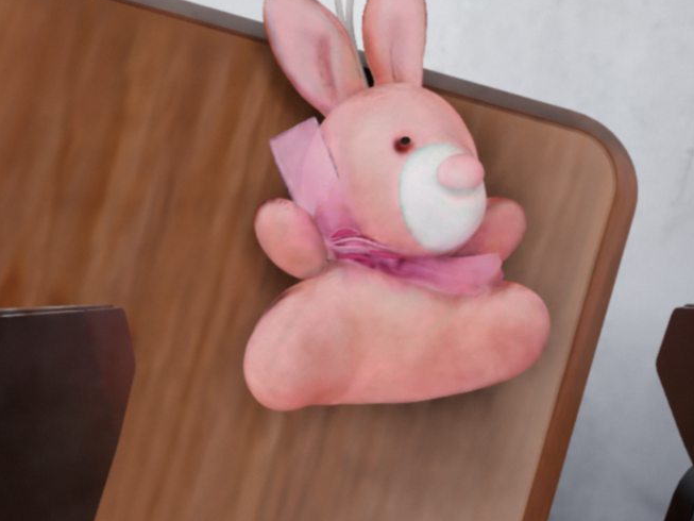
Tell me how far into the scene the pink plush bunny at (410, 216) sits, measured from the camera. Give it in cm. 15.6
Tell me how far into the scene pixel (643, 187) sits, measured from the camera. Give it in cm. 93.9
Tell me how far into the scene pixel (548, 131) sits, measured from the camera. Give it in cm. 18.7
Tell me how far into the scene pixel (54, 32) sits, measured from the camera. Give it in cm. 18.8
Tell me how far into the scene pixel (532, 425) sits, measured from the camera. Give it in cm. 18.6
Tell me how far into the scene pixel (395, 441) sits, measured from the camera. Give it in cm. 18.6
